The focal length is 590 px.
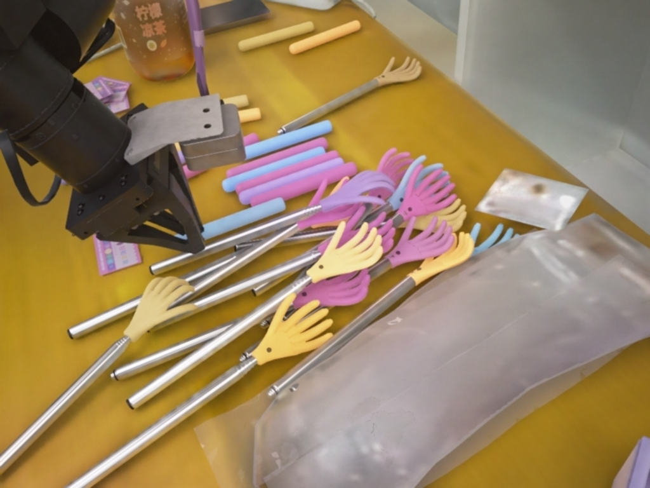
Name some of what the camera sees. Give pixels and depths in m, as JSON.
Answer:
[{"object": "yellow back scratcher", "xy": [280, 335], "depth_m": 0.423}, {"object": "pink back scratcher", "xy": [409, 209], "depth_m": 0.499}, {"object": "light orange handle", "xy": [342, 28], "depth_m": 0.786}, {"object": "clear plastic bag", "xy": [582, 274], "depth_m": 0.409}]

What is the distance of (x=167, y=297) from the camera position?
44.6 cm

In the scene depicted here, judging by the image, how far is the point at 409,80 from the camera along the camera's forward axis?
27.27 inches

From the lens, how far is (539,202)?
18.18 inches

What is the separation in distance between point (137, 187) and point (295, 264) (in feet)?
0.455

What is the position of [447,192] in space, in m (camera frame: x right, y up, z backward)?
(0.109, 0.045, -0.521)

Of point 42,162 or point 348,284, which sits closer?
point 42,162

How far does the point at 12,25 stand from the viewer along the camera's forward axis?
1.023ft

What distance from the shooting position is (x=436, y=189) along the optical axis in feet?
1.711

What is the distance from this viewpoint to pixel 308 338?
432mm

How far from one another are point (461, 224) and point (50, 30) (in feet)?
1.102

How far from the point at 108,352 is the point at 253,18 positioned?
58.4 centimetres

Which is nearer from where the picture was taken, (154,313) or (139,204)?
(139,204)

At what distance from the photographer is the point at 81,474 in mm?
367

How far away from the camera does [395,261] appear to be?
0.468m

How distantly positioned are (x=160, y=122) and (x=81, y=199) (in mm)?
76

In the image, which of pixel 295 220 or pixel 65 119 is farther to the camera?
pixel 295 220

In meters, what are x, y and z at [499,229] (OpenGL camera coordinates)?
(0.144, 0.012, -0.489)
